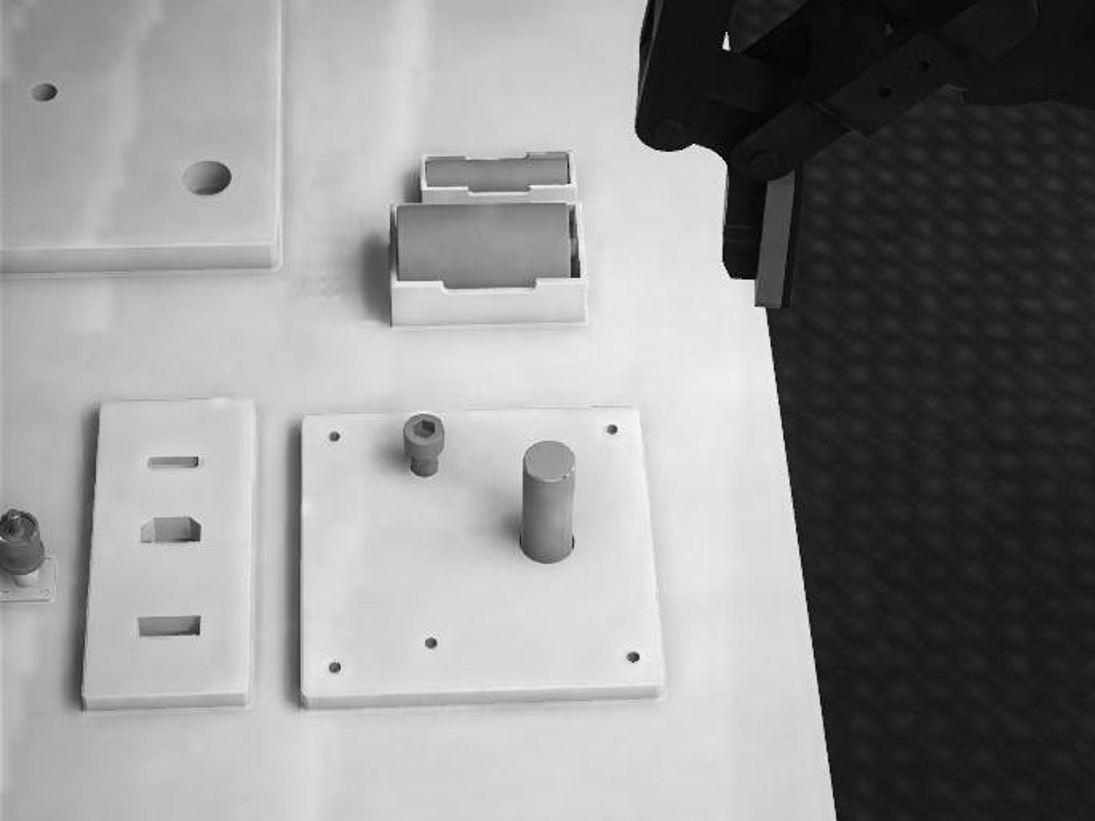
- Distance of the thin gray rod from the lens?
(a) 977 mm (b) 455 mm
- a
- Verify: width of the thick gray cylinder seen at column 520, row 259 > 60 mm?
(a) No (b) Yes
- a
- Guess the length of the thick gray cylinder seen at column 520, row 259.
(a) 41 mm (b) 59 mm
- b
